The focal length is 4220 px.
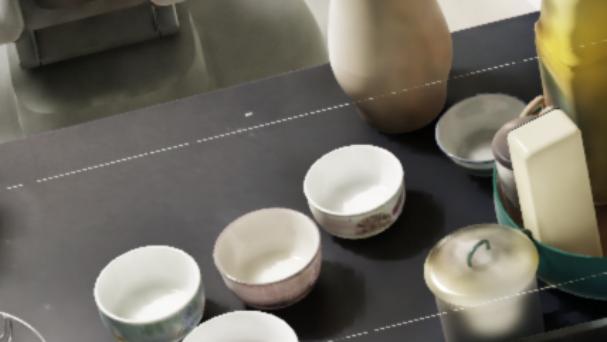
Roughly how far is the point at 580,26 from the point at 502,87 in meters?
0.353

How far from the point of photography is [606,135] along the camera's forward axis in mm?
4329

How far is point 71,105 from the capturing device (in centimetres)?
531.6

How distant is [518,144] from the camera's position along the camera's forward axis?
4205 millimetres

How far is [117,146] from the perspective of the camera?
462.4 cm

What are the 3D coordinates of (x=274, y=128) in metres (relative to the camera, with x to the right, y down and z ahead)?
(-0.032, -0.046, 4.601)

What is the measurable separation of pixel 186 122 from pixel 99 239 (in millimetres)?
190

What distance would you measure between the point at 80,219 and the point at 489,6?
619 mm

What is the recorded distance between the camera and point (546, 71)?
432.4cm

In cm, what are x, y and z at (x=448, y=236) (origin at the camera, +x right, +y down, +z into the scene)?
(14.7, 6.6, 426.7)

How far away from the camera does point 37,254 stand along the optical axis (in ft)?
14.835

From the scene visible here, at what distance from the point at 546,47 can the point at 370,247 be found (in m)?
0.307

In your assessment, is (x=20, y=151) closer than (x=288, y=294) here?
No

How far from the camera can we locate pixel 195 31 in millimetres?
5419

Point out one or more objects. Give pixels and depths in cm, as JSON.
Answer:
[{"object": "white bowl", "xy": [348, 178], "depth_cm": 449.9}, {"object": "pink patterned bowl", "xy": [255, 271], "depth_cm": 442.8}, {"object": "lidded cylindrical container", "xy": [488, 261], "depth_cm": 422.3}, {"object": "bottle", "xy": [366, 60], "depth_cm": 447.0}]

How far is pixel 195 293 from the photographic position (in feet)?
14.279
